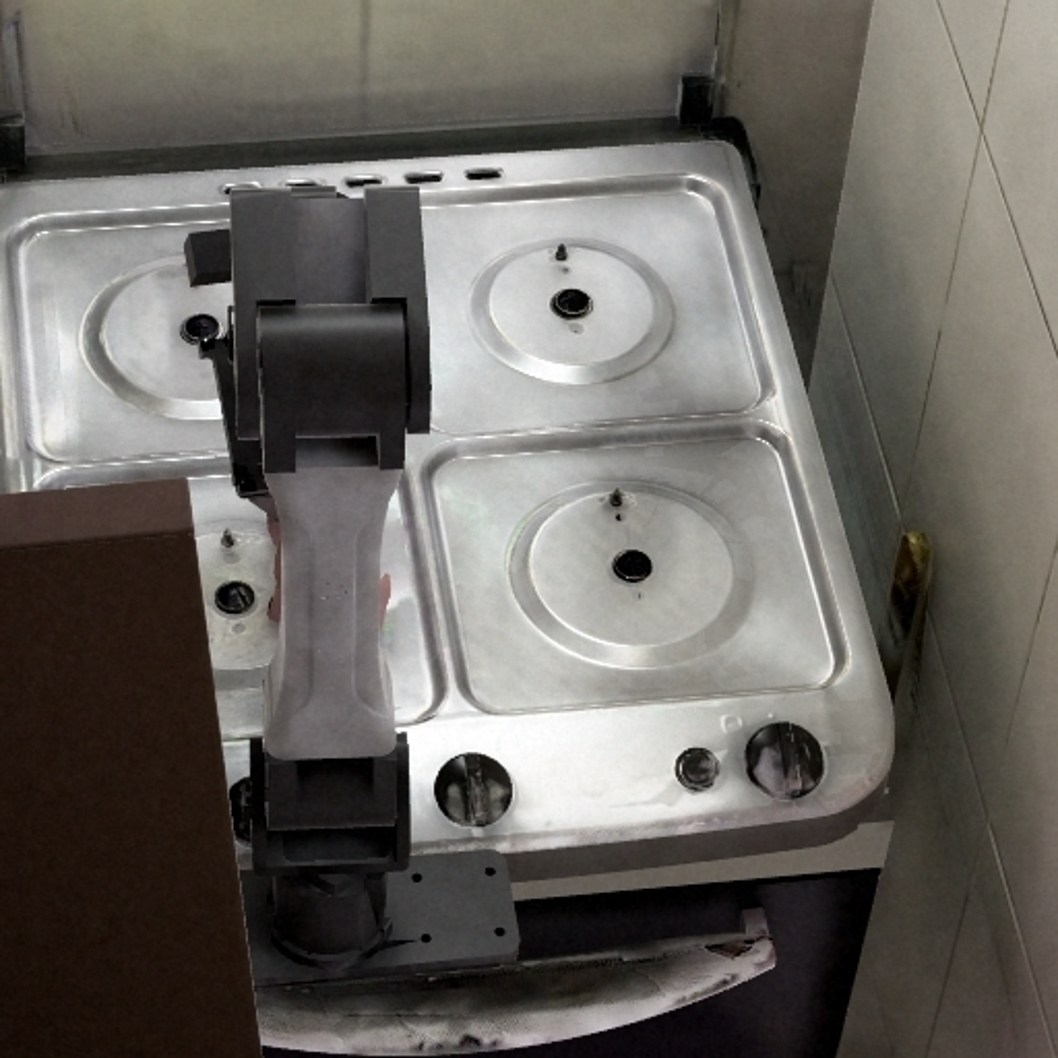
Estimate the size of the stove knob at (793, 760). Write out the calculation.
Actual size ≈ 4.8 cm
Edges: (743, 760), (824, 760)
Size in pixels = 824 - 743 = 81 px
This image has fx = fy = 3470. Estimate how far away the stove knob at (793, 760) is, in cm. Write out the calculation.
Distance = focal length × actual size / size in pixels = 3470 × 4.8 / 81 = 205.6 cm
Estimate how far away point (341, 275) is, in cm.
165.8
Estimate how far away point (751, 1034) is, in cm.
224.4
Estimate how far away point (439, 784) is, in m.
2.02
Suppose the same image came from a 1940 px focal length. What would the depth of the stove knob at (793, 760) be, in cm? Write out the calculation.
Distance = focal length × actual size / size in pixels = 1940 × 4.8 / 81 = 115.0 cm
